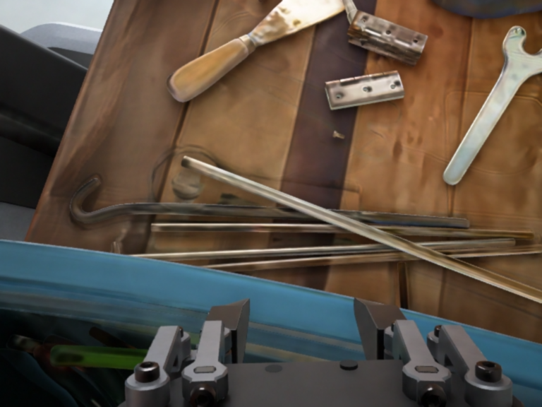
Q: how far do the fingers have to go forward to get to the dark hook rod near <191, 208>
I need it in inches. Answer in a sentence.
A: The dark hook rod near <191, 208> lies ahead of the gripper tips, along the gripper axis, by 6.3in.
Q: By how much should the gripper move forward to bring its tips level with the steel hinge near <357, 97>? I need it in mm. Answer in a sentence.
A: Projected onto the approach axis, the distance from the fingertips to the steel hinge near <357, 97> comes to 210mm.
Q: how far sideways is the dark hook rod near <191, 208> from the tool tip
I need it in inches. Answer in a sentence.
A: The arm's lateral step to align the jaws with the dark hook rod near <191, 208> is 3.1in left.
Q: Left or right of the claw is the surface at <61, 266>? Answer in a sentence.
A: The lateral correction needed for the surface at <61, 266> is to the left.
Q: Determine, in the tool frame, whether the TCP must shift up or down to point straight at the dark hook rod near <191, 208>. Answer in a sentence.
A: For pointing at the dark hook rod near <191, 208>, the required vertical shift in the tool frame is up.
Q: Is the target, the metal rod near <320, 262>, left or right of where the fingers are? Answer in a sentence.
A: To grasp the metal rod near <320, 262>, the jaws have to slide right.
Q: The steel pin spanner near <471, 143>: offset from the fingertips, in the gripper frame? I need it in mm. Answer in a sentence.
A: In the gripper's own frame, the offset from the fingertips to the steel pin spanner near <471, 143> is 144mm right, 74mm up and 200mm forward.
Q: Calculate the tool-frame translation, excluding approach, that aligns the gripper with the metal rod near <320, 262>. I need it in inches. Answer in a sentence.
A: In the gripper's frame, pointing the fingers straight at the metal rod near <320, 262> calls for a shift of 0.7in right and 0.6in down.
